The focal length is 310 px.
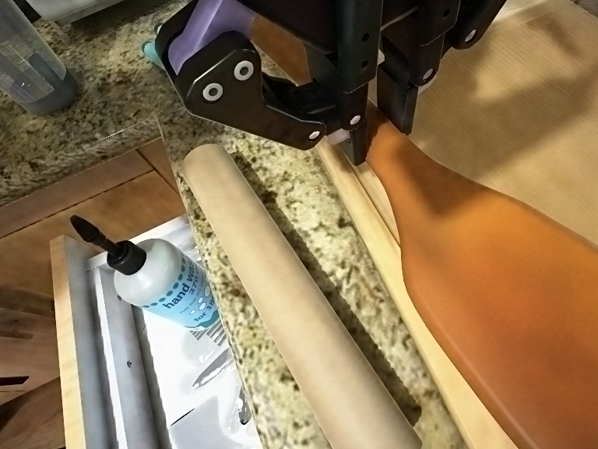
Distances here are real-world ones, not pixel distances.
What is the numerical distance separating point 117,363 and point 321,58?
1.215 ft

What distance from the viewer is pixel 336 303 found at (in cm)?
25.5

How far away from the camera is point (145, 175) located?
1.597ft

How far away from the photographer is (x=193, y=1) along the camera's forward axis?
85 mm

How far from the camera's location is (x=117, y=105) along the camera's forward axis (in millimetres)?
397

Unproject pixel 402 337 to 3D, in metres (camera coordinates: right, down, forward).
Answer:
(0.078, 0.086, 0.237)

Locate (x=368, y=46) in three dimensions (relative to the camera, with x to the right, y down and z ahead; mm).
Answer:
(20, -51, 90)

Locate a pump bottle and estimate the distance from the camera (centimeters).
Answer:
[163,287], 28.5 centimeters

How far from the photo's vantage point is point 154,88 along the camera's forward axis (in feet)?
1.32

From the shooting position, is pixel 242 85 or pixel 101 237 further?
pixel 101 237

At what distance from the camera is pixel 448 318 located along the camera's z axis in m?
0.13

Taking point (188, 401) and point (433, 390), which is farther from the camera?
point (188, 401)

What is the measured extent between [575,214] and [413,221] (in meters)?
0.17

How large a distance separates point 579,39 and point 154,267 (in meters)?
0.45

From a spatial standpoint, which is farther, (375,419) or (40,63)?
(40,63)

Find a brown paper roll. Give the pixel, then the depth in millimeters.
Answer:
(364, 397), 183 millimeters

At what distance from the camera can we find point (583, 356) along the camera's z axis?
0.366 feet

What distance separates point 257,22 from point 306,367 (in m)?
0.23

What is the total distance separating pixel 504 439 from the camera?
19.1 cm
